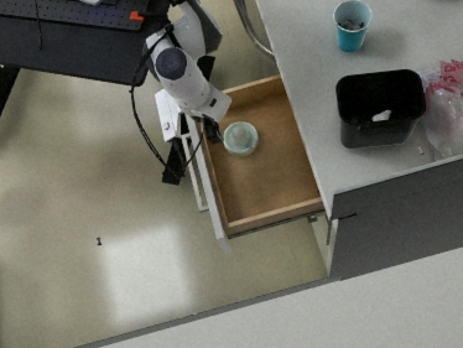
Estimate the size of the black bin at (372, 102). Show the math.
True size ≈ 19.7 cm
Edges: (336, 113), (425, 104)
Apparent size = √((425 - 336)² + (113 - 104)²) = 89 px
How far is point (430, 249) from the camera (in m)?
2.031
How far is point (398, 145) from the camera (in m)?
1.401
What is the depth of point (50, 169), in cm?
247.2
